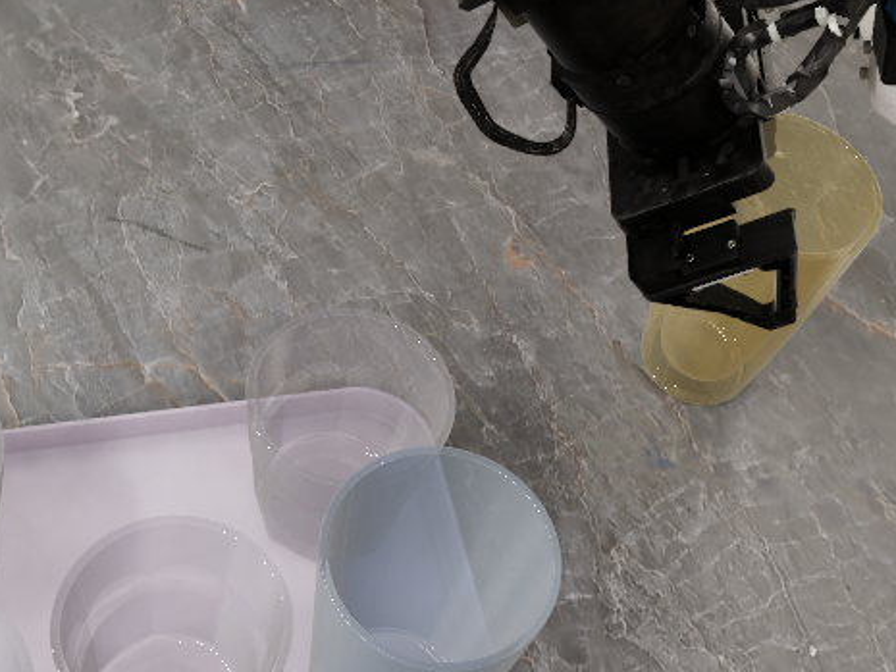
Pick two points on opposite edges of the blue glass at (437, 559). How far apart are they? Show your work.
Physical span: about 8.3 cm
Edges: (317, 559), (560, 559)
Apparent span = 560 - 317 = 243 px
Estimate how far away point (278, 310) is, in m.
0.72
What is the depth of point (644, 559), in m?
0.68
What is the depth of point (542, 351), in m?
0.74
